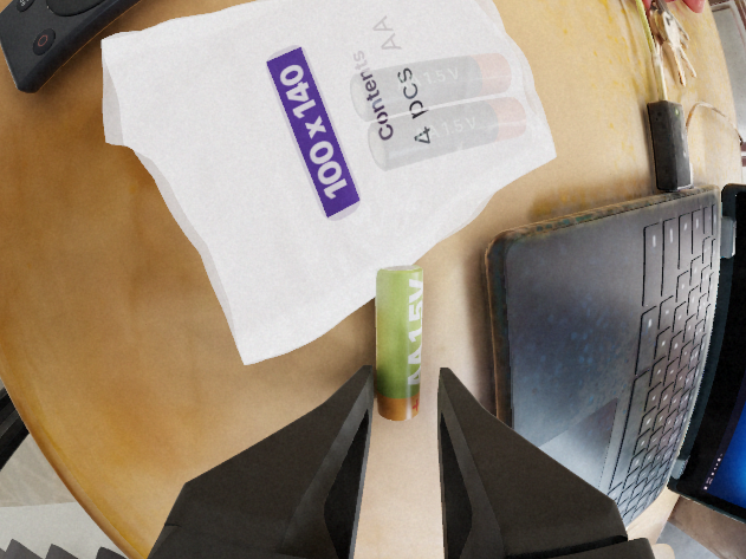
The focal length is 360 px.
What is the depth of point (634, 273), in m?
0.138
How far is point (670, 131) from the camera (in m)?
0.132
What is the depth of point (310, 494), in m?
0.047
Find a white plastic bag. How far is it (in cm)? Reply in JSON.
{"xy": [244, 125], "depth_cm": 7.7}
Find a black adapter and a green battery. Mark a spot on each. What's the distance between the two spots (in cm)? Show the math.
Black adapter: at (669, 135), depth ≈ 13.2 cm
Green battery: at (407, 330), depth ≈ 10.4 cm
Gap in the image plane ≈ 16.1 cm
Depth gap = 13.2 - 10.4 = 2.8 cm
Straight-line distance = √(gap in the image plane² + depth gap²) = √(16.1² + 2.8²) = 16.3 cm
